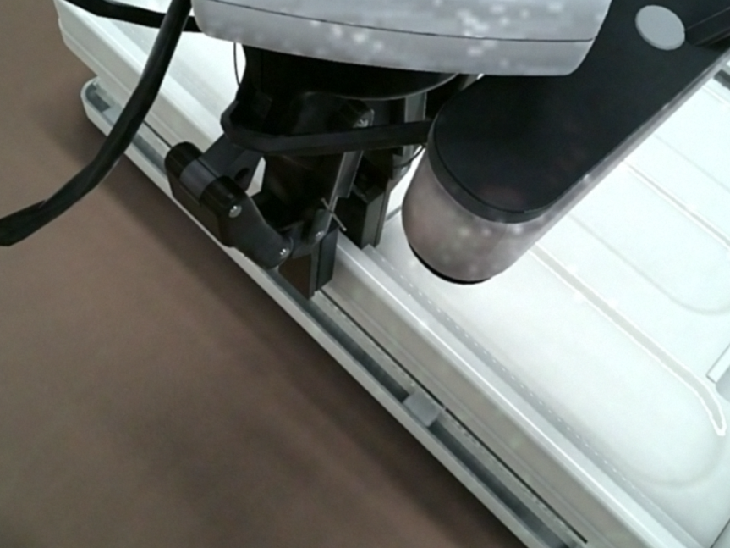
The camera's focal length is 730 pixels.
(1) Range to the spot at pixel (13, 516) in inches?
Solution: The spot at pixel (13, 516) sits about 14 in away.
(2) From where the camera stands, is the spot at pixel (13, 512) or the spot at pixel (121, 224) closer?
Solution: Looks like the spot at pixel (13, 512).
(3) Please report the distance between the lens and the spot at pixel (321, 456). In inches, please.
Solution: 15 in, roughly.
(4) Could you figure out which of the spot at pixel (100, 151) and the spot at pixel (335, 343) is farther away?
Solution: I'd go with the spot at pixel (335, 343).
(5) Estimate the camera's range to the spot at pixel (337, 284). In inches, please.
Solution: The camera is 13 in from the spot at pixel (337, 284).
